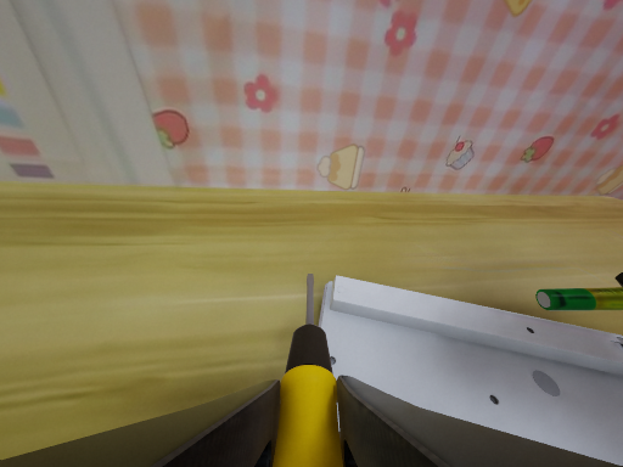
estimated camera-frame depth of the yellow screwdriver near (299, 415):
4.9 centimeters
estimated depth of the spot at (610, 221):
32.5 centimeters
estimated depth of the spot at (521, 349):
13.5 centimeters
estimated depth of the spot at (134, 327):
13.5 centimeters
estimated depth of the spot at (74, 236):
19.1 centimeters
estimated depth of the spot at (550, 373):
12.8 centimeters
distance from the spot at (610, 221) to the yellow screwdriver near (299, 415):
55.5 centimeters
